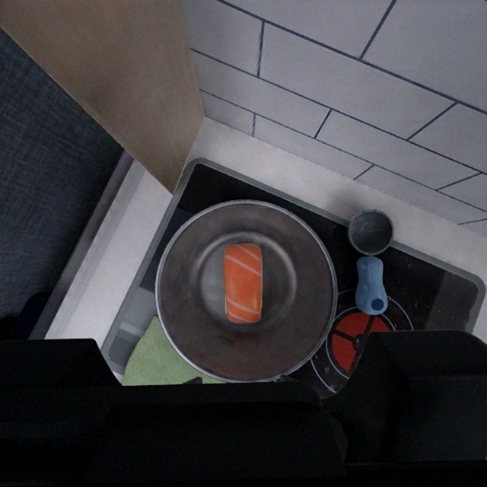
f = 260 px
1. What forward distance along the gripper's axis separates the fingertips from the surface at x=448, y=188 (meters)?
0.077 m
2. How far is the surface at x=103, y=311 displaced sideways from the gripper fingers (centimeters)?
11.7 cm to the left
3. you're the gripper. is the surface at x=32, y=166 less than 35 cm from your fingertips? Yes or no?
yes
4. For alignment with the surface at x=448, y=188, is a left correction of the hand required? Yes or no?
no
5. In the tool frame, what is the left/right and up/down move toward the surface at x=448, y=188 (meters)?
0.149 m to the right; 0.096 m up
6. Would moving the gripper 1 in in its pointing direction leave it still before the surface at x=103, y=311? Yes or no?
yes
